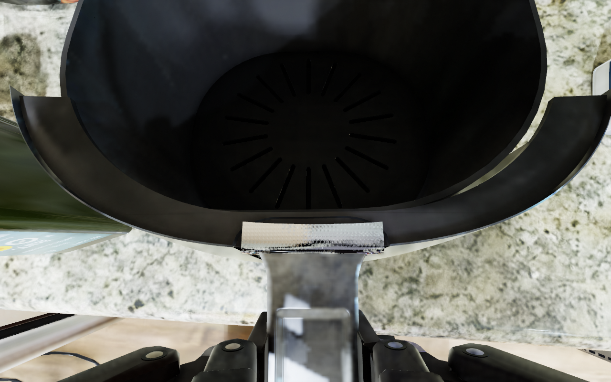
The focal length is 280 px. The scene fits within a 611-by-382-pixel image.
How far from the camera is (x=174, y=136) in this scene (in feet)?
0.722

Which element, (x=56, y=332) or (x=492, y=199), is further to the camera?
(x=56, y=332)

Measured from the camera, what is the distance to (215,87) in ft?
0.846

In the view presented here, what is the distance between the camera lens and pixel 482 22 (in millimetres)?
161

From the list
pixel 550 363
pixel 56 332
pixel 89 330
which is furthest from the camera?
pixel 550 363

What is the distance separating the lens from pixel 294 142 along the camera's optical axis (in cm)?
23.9

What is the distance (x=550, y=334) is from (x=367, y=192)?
0.204 m

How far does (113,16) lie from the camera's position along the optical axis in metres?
0.152

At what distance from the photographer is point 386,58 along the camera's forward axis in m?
0.254

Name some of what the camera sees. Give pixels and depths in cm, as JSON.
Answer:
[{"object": "air fryer basket", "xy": [307, 116], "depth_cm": 24.6}]

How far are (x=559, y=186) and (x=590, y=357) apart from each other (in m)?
1.553

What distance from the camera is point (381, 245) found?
94 millimetres

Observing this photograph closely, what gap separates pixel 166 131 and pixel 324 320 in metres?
0.181

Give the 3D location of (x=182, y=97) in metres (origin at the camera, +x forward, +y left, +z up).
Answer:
(0.228, 0.100, 0.076)

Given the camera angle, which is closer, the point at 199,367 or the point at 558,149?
the point at 199,367

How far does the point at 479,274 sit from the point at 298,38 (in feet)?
0.888

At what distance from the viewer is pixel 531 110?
0.367ft

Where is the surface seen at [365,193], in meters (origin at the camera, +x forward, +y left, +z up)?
(0.224, -0.048, -0.002)
